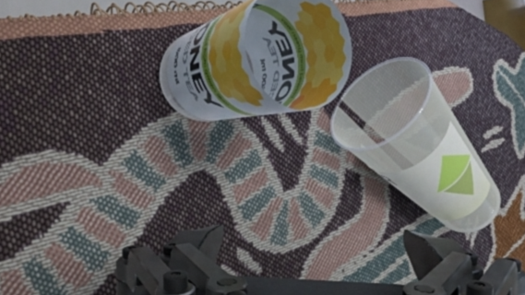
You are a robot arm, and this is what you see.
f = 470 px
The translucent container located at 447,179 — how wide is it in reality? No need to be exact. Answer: About 0.07 m.
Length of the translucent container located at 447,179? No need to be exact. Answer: Looks like 0.15 m.
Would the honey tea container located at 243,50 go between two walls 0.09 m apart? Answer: yes
